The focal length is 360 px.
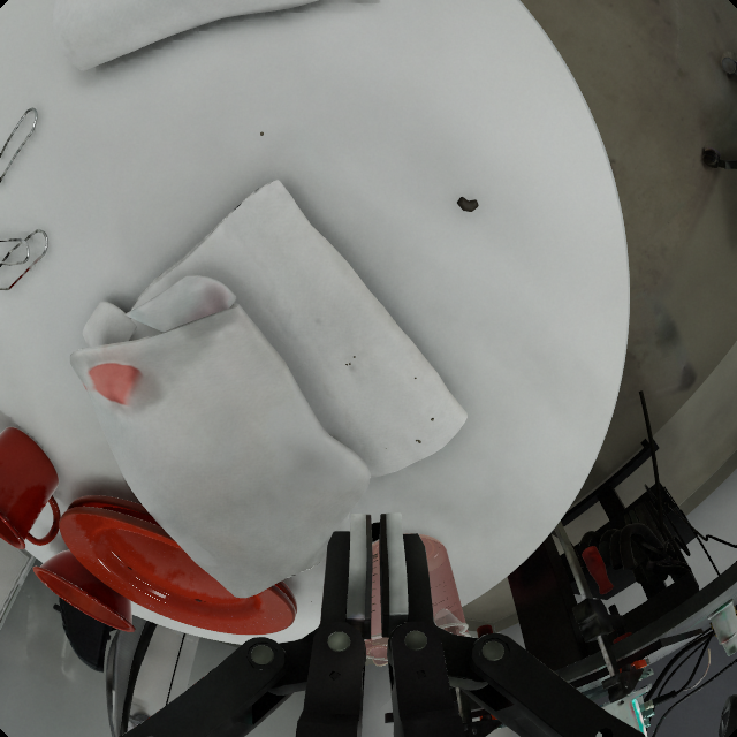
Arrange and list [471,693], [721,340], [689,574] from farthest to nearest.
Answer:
[721,340] → [689,574] → [471,693]

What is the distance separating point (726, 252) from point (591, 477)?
109.5 cm

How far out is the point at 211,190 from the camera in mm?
133

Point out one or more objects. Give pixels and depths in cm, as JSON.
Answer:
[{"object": "white cloth", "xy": [220, 410], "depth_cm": 13.5}]

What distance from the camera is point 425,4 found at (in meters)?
0.09

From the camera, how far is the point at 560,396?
0.19 m

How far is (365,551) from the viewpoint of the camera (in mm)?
92

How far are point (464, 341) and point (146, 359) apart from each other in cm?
14.3

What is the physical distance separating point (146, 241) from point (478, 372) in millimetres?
181

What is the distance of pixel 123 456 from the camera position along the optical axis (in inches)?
5.15

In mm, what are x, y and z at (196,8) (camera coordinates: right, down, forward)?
(-67, -140, 74)

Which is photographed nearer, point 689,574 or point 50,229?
point 50,229

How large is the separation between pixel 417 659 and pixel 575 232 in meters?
0.18

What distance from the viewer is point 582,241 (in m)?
0.14

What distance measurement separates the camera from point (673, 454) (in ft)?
4.15

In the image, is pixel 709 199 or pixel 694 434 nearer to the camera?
pixel 709 199

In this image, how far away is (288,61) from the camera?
0.10 meters

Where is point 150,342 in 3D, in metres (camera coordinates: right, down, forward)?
(-0.084, -0.010, 0.118)
